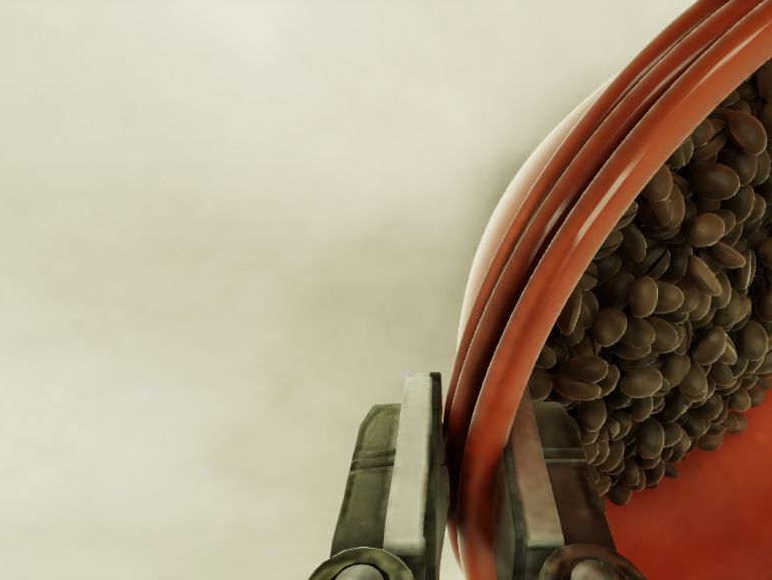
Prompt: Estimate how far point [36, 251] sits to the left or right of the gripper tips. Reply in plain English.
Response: The off-center distance of point [36, 251] from the gripper centerline is 9.9cm to the left.

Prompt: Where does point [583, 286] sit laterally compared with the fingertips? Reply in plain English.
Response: The arm's lateral step to align the jaws with point [583, 286] is 2.3cm to the right.

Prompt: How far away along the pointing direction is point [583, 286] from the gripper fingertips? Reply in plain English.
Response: The forward distance from the fingertips along the tool axis to point [583, 286] is 1.1cm.

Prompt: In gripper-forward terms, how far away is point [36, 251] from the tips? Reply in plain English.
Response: Looking down the gripper's axis, the fingertips are behind point [36, 251] by 3.1cm.

